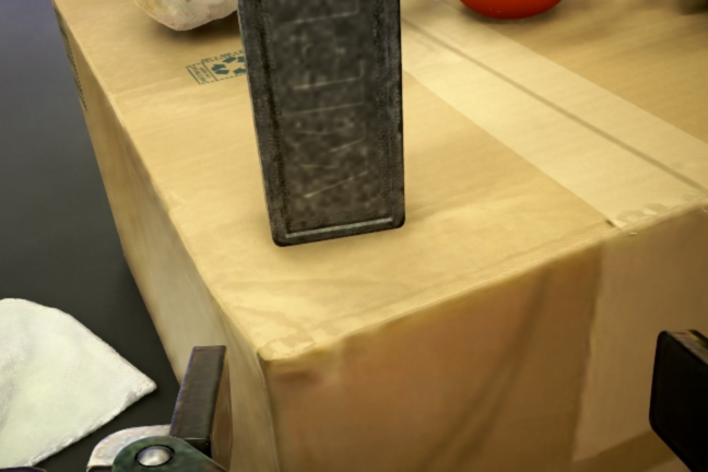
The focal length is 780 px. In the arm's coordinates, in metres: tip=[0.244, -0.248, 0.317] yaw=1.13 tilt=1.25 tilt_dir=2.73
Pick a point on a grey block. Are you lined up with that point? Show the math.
Grey block: at (352, 143)
Spot straight below the gripper: below the picture
Offset right in the picture ≈ -0.007 m
Offset up in the picture ≈ 0.118 m
Picture right, in the arm's axes = (cos(yaw), sin(yaw)) = (cos(1.13), sin(1.13)) = (0.427, 0.904)
Picture up, in the arm's axes = (-sin(yaw), cos(yaw)) = (-0.904, 0.427)
Move = offset right × picture right + offset up × picture up = -0.007 × (0.427, 0.904) + 0.118 × (-0.904, 0.427) = (-0.110, 0.044) m
New position = tip + move = (0.244, -0.248) + (-0.110, 0.044) = (0.134, -0.204) m
Distance to move = √((-0.110)² + 0.044²) = 0.118 m
Lined up (within 0.02 m)? 0.118 ≥ 0.02, so no
